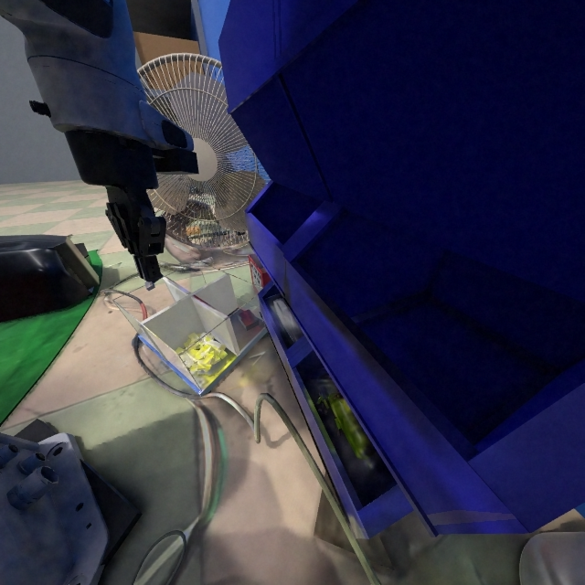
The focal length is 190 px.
> The spot at pixel (69, 94) and the electric cable @ (369, 568): which of them is farther from the lens? Answer in a sentence.
The spot at pixel (69, 94) sits farther back.
> In this picture, how far from the camera is the clear plastic parts bin @ (226, 340), in centimeters? Tell me briefly.
Maybe 28.0 centimeters.
> Looking at this photo, is the spot at pixel (288, 483) or the large dark plastic panel @ (50, 281) farther from where the picture was taken? Answer in a sentence.
The large dark plastic panel @ (50, 281) sits farther back.
> i need the depth for the spot at pixel (472, 512)
Measure in centimeters. Answer in a sentence.
The depth is 4.8 centimeters.
> What depth does the camera see the floor fan @ (193, 101) at, in centimeters? Tell me briefly.
Roughly 43.5 centimeters from the viewpoint.
